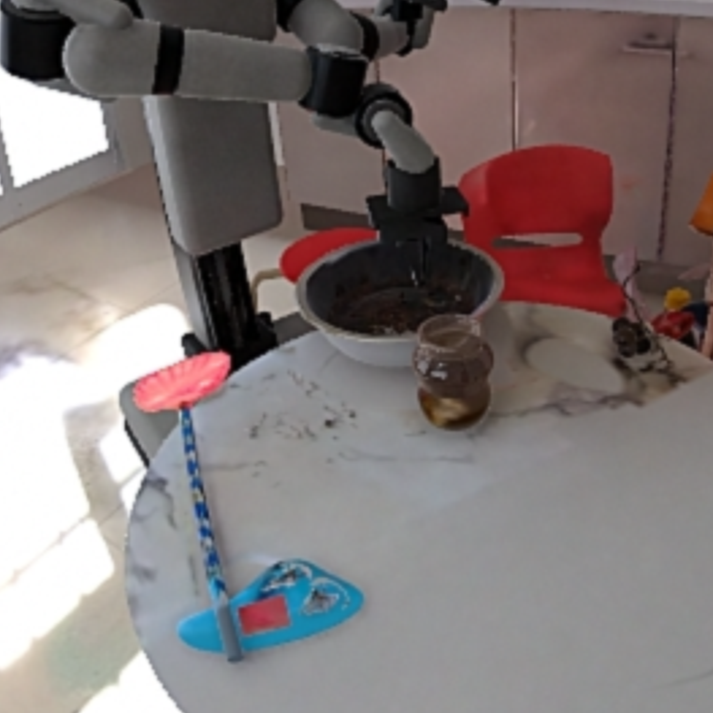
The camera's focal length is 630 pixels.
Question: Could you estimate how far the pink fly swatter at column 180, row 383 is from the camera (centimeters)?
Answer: Roughly 82.5 centimetres.

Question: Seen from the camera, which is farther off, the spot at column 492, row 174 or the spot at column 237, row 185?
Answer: The spot at column 492, row 174 is the more distant one.

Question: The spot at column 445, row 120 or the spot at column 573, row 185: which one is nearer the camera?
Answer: The spot at column 573, row 185.

